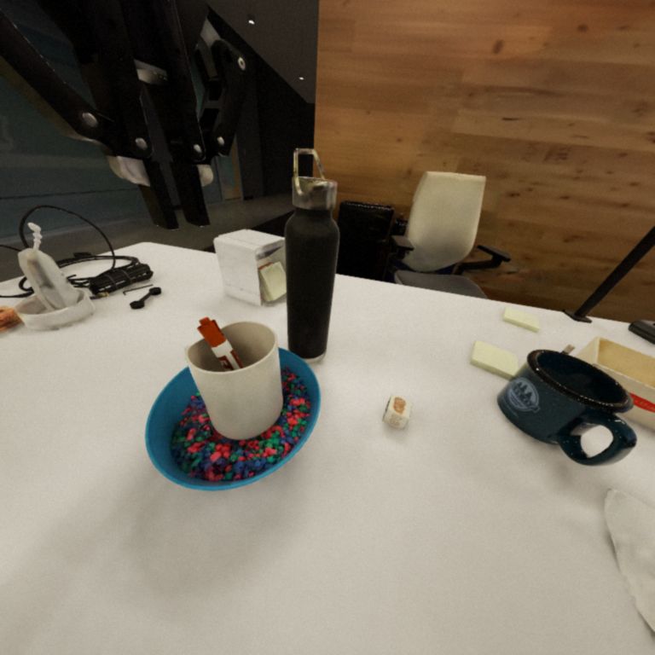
1. Calculate the distance from the dark teal mug at (559,381) to the chair at (438,238).
Roughly 1315 millimetres in a straight line.
2. Is the marker at (229,361) more in the foreground than the off-white container at (227,393)? Write 1 for yes and 0 for no.
0
3. How far from the camera would you say the dark teal mug at (559,381) is?
I'd estimate 328 millimetres.
